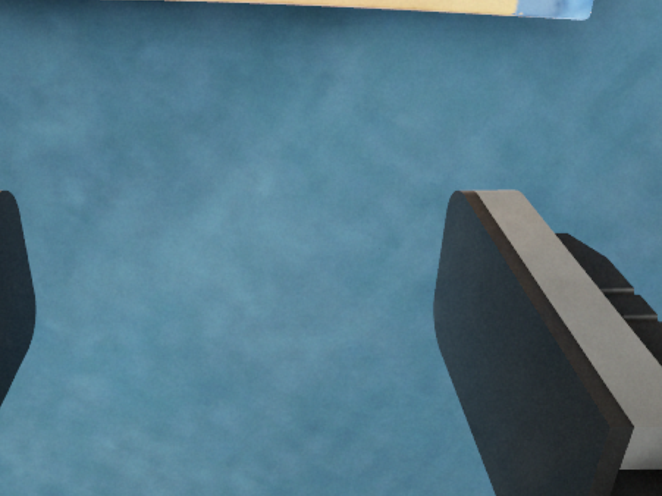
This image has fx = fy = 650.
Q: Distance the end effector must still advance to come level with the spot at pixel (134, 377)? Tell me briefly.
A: Still 6.6 cm.
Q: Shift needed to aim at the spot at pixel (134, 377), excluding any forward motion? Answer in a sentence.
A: 3.0 cm to the left and 7.9 cm down should do it.
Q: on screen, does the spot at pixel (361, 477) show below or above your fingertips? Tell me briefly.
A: The spot at pixel (361, 477) appears below the fingertips in the camera image.
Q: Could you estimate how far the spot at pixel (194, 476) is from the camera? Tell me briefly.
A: About 18.9 cm.
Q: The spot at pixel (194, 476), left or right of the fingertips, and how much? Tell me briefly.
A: Just about 1.5 cm to the left.
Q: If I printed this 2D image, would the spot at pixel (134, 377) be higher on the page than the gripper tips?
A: No.
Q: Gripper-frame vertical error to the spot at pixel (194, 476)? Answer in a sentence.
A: Go 11.7 cm down.
